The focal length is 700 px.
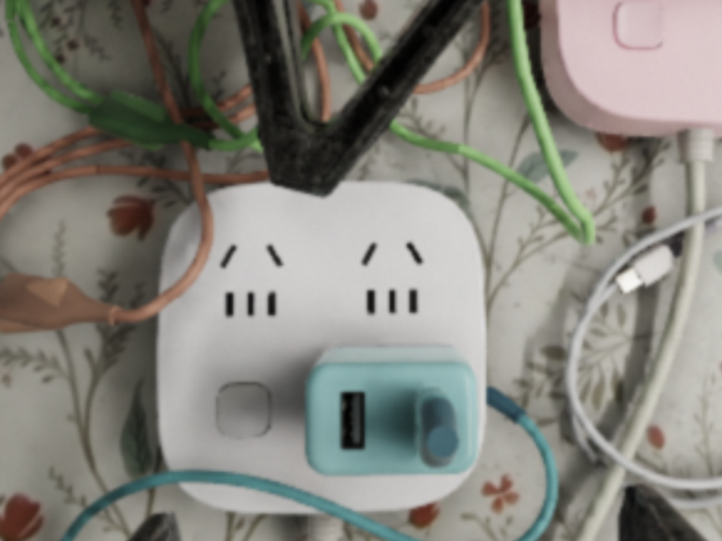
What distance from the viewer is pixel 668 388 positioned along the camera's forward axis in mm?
238

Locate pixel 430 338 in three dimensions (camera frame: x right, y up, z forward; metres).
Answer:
(0.022, -0.019, 0.211)

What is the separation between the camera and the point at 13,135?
250 mm

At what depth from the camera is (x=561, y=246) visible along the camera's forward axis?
0.240 m

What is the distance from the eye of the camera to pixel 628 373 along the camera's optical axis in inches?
9.41

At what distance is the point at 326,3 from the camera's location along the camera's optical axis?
224 millimetres

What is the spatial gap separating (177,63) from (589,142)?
148mm

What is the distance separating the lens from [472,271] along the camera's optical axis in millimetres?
211

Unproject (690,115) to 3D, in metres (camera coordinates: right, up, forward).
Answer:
(0.103, 0.049, 0.207)

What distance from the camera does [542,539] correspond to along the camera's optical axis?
241mm

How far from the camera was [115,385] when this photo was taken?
0.814 ft
